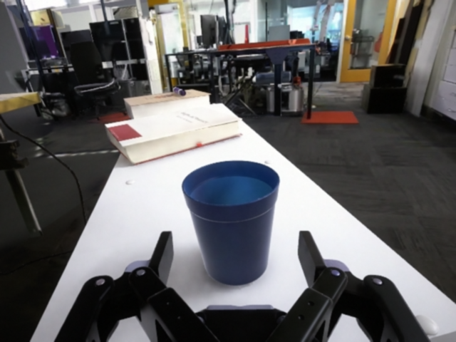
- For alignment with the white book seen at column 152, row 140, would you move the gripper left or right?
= left
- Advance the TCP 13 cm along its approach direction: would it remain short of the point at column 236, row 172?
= no
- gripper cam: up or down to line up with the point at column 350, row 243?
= down
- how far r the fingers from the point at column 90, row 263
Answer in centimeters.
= 15.2
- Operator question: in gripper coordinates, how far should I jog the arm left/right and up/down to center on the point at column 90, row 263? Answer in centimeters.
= left: 13.6, down: 5.8
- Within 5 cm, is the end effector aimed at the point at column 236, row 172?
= yes
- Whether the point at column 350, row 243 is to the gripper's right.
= yes
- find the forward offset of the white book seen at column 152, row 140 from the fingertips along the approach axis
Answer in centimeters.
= 29.0
